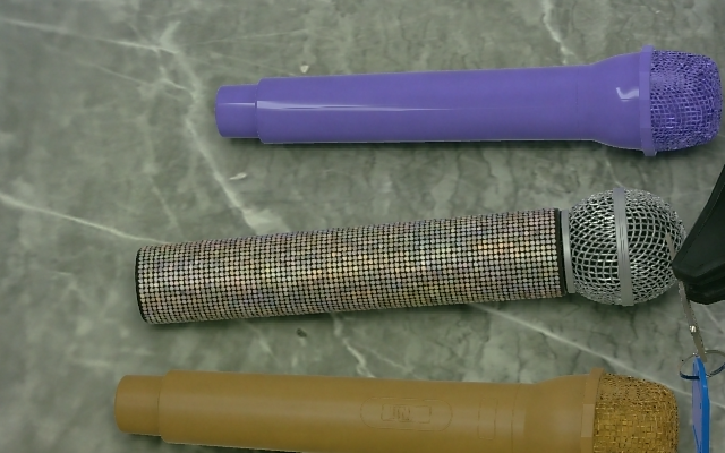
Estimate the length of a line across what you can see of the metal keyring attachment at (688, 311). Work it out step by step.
Actual span ≈ 3.2 cm
Endpoints: (678, 278), (705, 363)
Apparent span = sqrt((705 - 678)^2 + (363 - 278)^2) = 89 px
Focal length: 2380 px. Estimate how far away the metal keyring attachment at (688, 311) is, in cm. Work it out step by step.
Depth = focal length * actual span / apparent span = 2380 * 3.2 / 89 = 85.6 cm
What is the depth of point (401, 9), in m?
1.193
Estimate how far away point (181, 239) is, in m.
1.099
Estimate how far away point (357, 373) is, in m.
1.032
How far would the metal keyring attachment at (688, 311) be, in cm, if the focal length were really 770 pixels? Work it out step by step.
Depth = focal length * actual span / apparent span = 770 * 3.2 / 89 = 27.7 cm
